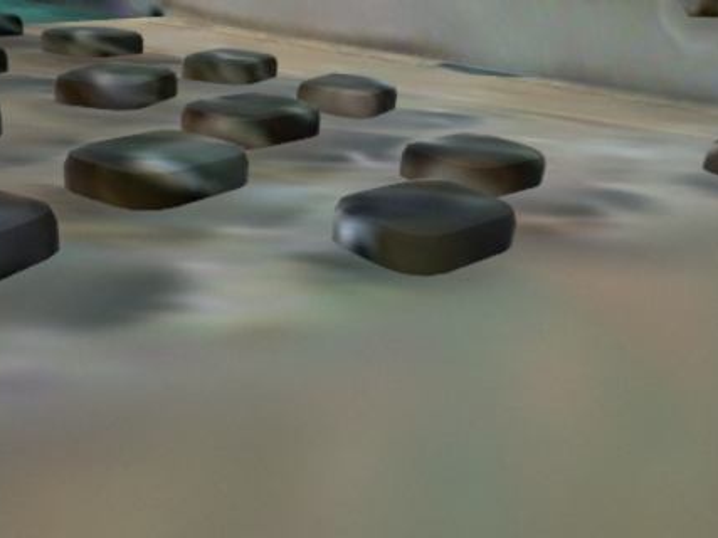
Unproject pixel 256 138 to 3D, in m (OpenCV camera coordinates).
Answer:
(-0.024, -0.031, 0.174)

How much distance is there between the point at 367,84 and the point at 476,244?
0.374 ft

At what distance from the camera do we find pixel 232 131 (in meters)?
0.171

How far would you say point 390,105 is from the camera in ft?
0.742

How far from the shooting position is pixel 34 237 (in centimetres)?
10.7

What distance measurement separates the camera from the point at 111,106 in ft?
0.643

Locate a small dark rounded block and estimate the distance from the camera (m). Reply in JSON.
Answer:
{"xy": [175, 172], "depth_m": 0.133}

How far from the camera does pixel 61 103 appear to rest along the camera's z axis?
7.79 inches

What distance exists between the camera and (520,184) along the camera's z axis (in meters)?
0.162

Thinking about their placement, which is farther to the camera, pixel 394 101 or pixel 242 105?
pixel 394 101

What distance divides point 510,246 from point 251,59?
0.147 metres

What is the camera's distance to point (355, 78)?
0.758 feet

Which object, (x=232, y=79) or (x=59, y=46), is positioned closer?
(x=232, y=79)

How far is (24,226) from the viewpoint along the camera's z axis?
106 millimetres

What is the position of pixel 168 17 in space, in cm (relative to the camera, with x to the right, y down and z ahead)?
(-10.5, -13.9, 40.7)

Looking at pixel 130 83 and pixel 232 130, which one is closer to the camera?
pixel 232 130

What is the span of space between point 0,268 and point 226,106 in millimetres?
88

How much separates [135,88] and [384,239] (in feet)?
0.367
